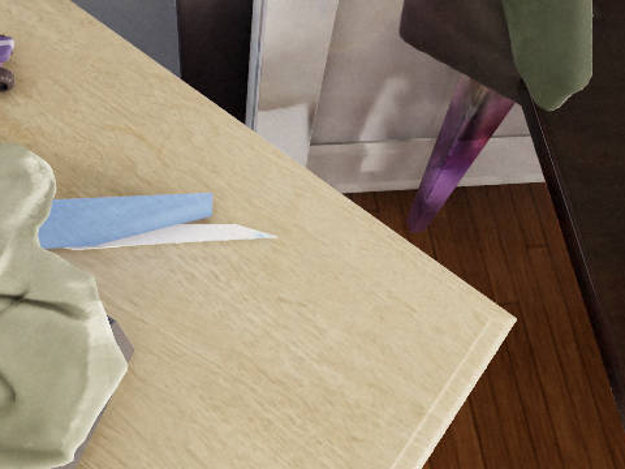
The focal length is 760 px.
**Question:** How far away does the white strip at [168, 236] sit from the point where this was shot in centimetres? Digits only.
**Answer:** 73.0

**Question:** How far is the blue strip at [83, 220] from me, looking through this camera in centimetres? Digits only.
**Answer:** 67.6

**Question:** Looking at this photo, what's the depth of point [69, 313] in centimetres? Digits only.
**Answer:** 39.1

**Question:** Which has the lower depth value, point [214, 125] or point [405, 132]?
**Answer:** point [214, 125]

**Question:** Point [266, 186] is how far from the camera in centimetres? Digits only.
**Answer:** 77.2

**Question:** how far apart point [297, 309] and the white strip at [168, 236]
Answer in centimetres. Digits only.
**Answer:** 14.0

